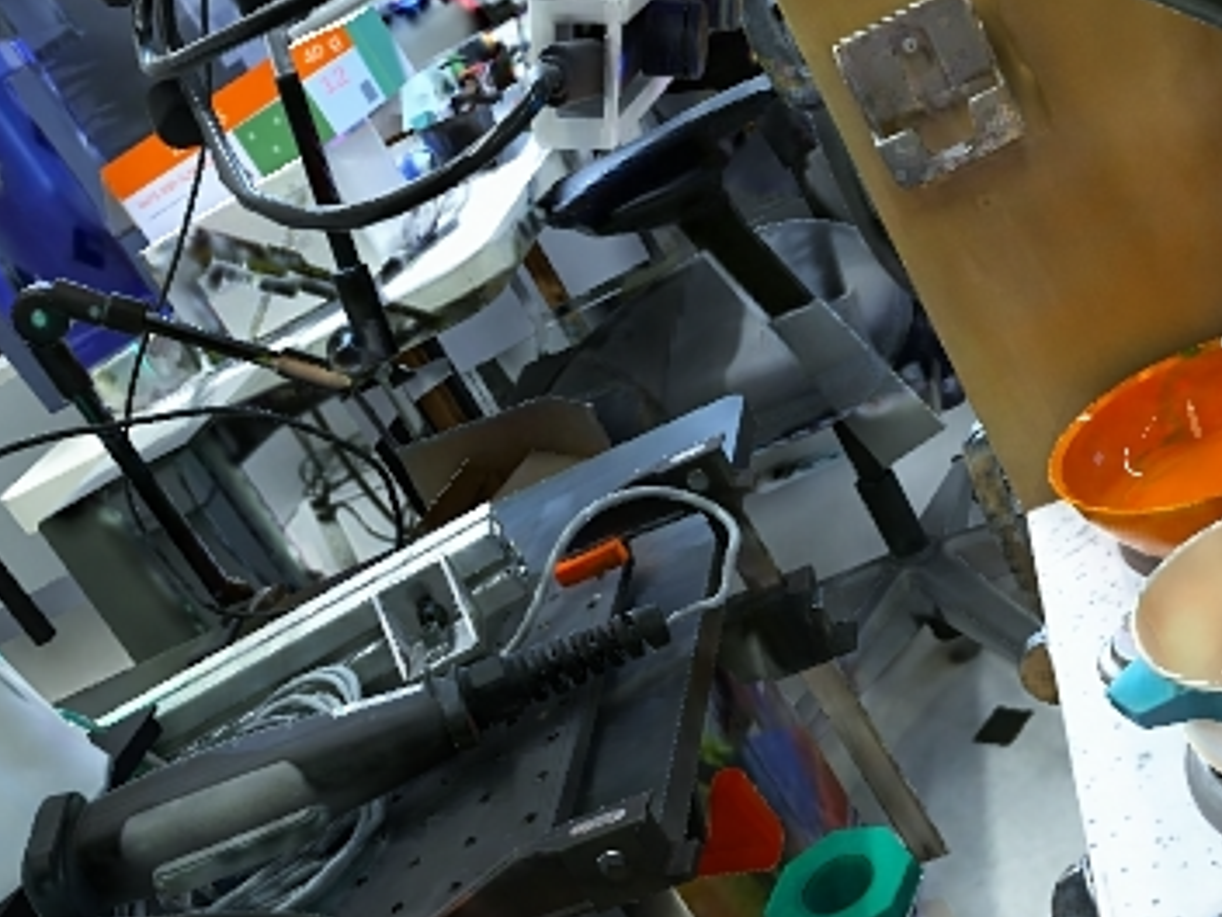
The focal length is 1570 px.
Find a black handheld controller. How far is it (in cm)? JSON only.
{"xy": [213, 818], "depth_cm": 59.6}
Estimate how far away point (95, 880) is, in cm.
60.1
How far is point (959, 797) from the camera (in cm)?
166.0
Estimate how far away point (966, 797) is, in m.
1.65
